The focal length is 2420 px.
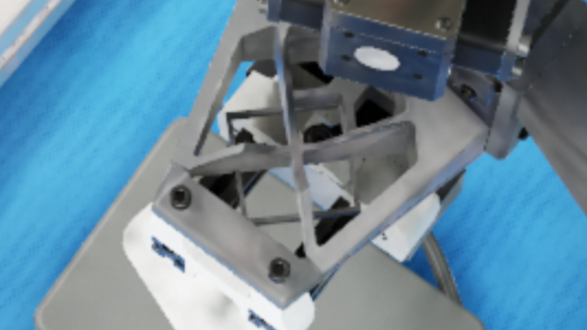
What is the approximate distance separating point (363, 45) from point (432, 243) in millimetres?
170

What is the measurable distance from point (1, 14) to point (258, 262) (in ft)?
0.537

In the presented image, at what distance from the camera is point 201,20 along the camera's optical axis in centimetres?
73.0

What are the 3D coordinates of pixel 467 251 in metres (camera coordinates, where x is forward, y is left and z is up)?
(0.705, -0.051, -0.025)

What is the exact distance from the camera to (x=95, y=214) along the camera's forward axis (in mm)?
706

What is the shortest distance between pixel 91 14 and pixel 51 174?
0.053m

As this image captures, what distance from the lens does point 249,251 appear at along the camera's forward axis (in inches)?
22.33

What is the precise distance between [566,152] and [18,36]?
0.764 ft

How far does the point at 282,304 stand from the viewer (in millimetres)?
566

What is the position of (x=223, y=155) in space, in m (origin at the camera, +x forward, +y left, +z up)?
(0.569, 0.017, 0.002)

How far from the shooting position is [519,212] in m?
0.710

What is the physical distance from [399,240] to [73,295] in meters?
0.114

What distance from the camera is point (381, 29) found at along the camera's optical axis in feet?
1.664

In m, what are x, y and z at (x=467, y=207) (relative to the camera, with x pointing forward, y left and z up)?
(0.710, -0.051, -0.013)

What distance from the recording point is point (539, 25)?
1.799ft

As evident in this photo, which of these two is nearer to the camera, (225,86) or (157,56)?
(225,86)

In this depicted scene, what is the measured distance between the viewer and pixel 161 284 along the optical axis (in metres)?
0.669

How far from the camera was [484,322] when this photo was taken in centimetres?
69.7

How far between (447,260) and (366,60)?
190 millimetres
